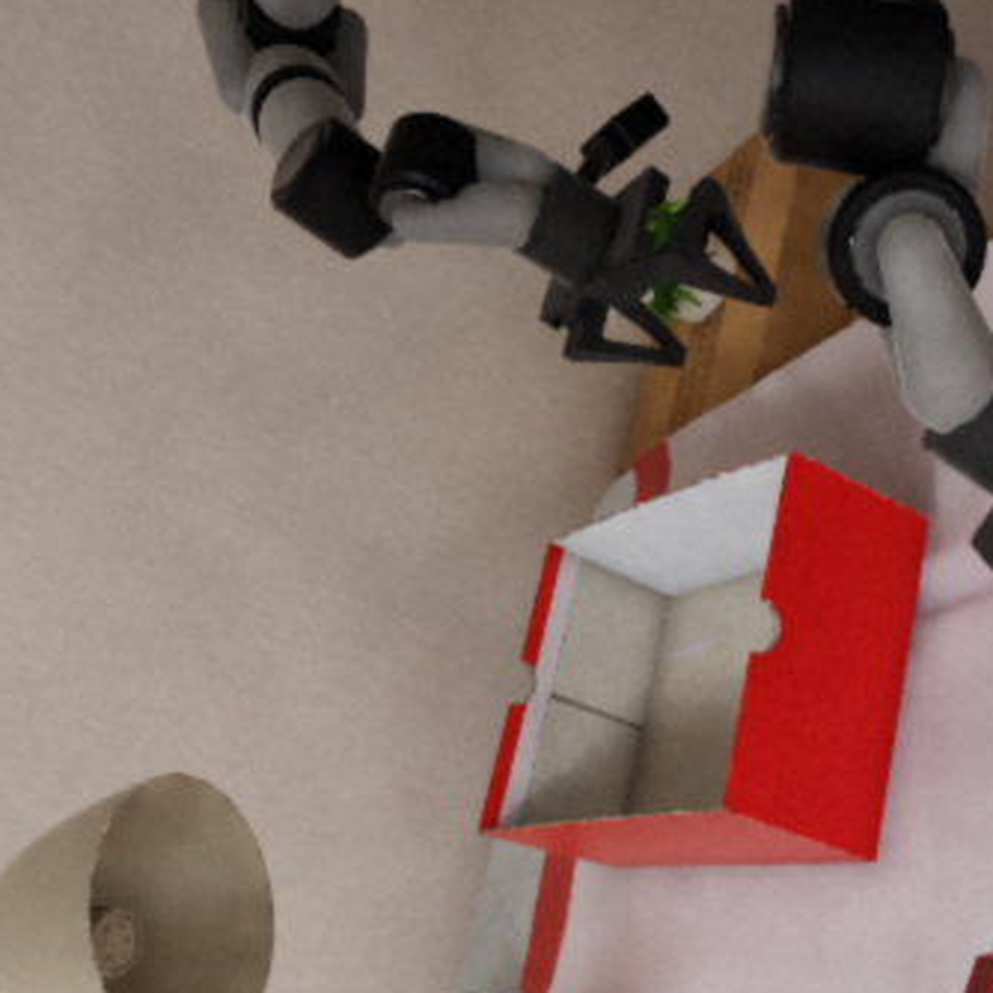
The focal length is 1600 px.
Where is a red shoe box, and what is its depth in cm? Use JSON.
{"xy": [792, 774], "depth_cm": 81.9}
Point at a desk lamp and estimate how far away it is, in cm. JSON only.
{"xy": [153, 914], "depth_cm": 82.4}
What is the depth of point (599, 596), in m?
1.07
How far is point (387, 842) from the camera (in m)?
1.23
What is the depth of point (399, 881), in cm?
122.5
